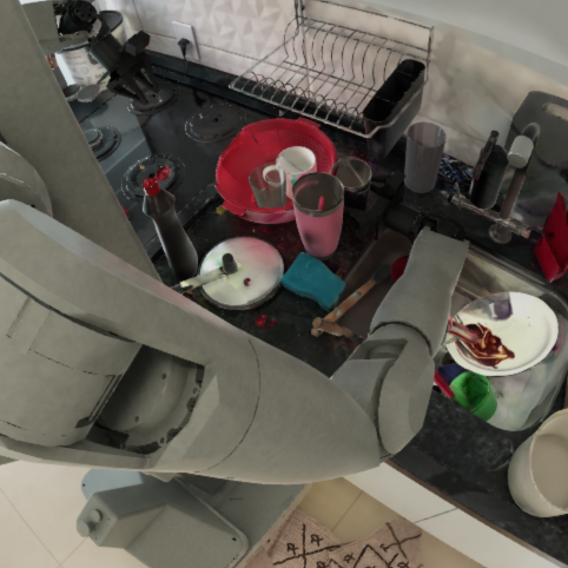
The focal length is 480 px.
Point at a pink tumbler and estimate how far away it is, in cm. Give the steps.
Location: (306, 200)
Endpoints: (296, 216), (342, 216)
Size in pixels = 342 - 296 = 46 px
Actual size ≈ 8.3 cm
Distance = focal length × actual size / size in pixels = 480 × 8.3 / 46 = 86.6 cm
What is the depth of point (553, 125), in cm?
71.4
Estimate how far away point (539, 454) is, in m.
0.616
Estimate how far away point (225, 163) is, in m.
1.041
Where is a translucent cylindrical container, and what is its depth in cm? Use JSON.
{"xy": [421, 179], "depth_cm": 94.5}
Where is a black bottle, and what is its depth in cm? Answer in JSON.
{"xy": [173, 243], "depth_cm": 87.0}
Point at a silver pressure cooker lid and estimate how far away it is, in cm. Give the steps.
Location: (211, 278)
Endpoints: (211, 302), (270, 242)
Size in pixels = √((270 - 211)² + (302 - 242)²) = 84 px
Actual size ≈ 17.3 cm
Distance = focal length × actual size / size in pixels = 480 × 17.3 / 84 = 98.9 cm
